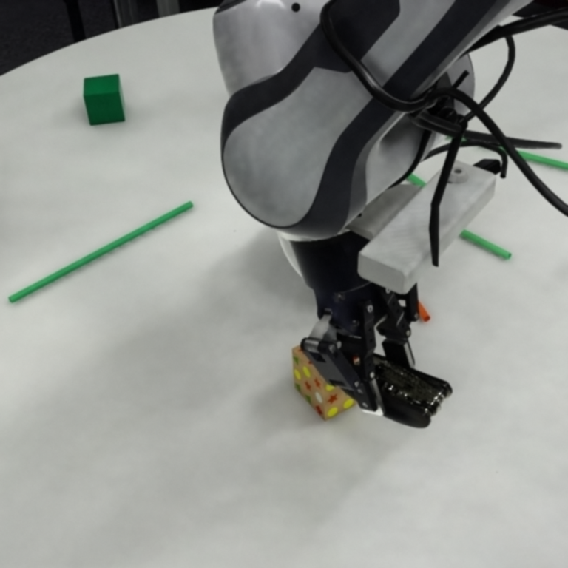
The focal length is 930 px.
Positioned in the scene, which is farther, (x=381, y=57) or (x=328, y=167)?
(x=328, y=167)

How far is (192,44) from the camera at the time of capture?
1.459 meters

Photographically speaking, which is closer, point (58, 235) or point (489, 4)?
point (489, 4)

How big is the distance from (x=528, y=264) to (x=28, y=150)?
2.223 ft

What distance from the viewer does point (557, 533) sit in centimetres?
77.2

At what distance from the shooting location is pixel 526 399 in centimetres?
88.1

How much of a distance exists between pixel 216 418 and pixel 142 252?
0.273 m

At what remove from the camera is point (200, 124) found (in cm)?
128.1

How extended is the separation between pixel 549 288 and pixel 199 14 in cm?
82.3

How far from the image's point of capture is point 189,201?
1.136 metres

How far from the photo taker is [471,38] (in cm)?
43.0

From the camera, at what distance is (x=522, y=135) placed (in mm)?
1211

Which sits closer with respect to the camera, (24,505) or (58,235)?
(24,505)

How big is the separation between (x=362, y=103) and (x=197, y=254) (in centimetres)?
62.2

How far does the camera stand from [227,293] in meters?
1.018

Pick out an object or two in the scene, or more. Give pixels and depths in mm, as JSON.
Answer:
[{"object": "green cube", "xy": [97, 89], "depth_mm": 1273}, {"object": "green straw", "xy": [115, 243], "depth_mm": 1085}]

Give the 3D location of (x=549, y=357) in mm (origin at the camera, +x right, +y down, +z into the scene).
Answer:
(262, 73, 919)

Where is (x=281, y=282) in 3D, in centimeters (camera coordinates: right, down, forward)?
(-0.3, -0.2, 102.7)
